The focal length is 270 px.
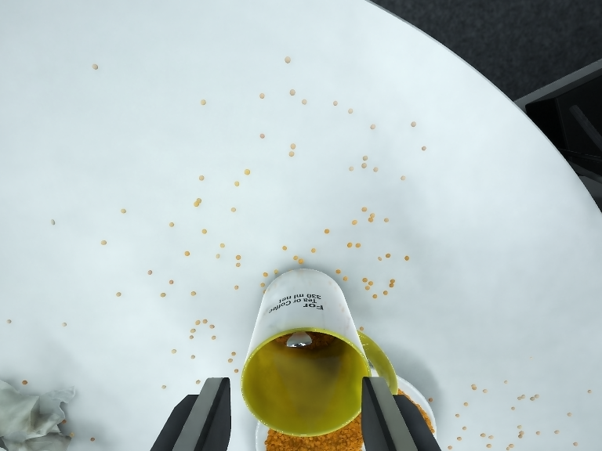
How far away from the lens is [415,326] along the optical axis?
26.9 centimetres

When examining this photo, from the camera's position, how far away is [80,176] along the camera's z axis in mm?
229

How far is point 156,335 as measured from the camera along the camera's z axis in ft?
0.881

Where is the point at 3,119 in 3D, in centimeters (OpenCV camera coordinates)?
(-24.6, -8.8, 21.7)

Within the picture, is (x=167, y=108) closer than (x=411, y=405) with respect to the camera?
No

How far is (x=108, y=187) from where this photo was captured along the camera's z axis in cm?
23.2

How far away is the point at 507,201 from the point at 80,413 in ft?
1.604

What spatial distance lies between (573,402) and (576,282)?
0.482 feet

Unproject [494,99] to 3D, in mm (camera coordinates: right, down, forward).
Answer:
(157, -103, 218)

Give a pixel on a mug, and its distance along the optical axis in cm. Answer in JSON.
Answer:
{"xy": [270, 386], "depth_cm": 20.0}

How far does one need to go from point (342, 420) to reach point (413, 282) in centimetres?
13.6

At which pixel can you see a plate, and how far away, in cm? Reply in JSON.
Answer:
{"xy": [427, 409], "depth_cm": 27.0}

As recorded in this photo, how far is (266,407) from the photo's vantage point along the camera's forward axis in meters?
0.183

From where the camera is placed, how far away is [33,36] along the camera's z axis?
20.3 cm

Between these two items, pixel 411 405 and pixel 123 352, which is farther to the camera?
pixel 123 352

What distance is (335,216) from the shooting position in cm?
24.1

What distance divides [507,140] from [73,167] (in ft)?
1.218

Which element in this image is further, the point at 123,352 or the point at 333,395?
the point at 123,352

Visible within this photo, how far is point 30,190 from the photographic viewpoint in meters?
0.232
